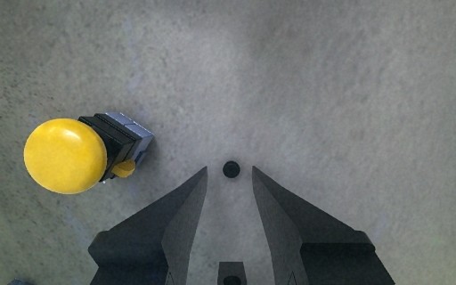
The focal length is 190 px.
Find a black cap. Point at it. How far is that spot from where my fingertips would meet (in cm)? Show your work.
Where the fingertips would meet: pixel (229, 169), depth ≈ 15.0 cm
Black cap: pixel (232, 168), depth ≈ 15.9 cm
Ahead = object depth - fingertip depth = 15.9 - 15.0 = 0.9 cm
Right of the fingertips ≈ 0.3 cm
Down from the fingertips ≈ 0.1 cm
Distance = sqrt(ahead^2 + right^2 + down^2) = sqrt(0.9^2 + 0.3^2 + 0.1^2) = 1.0 cm
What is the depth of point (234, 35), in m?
0.15
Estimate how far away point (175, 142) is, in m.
0.16
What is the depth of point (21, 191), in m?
0.17
